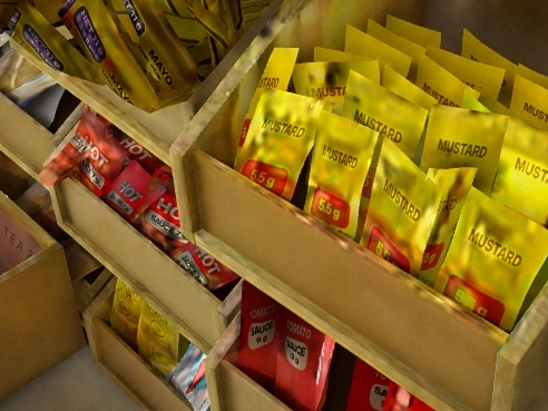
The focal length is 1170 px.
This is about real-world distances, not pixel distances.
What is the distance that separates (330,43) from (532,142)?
121mm

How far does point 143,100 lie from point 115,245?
0.618ft

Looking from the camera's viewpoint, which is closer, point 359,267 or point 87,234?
point 359,267

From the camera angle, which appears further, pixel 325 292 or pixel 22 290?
pixel 22 290

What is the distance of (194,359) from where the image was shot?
682 millimetres

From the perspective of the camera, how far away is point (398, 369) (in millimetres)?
427

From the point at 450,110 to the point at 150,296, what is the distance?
0.885ft

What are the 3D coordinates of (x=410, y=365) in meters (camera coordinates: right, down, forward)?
(0.050, 0.058, 0.426)

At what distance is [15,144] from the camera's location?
2.407 feet

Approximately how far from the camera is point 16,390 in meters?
0.766

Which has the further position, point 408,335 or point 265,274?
point 265,274

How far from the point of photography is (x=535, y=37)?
1.641 ft

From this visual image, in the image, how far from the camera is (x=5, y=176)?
0.867 m

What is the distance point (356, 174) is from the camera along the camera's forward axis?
42.7cm

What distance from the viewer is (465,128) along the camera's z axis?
0.416 m

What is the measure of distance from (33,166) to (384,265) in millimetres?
374

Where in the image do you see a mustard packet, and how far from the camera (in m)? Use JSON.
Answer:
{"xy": [408, 188], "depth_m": 0.414}

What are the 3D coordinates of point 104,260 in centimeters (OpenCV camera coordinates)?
(-9.7, 3.1, 66.2)
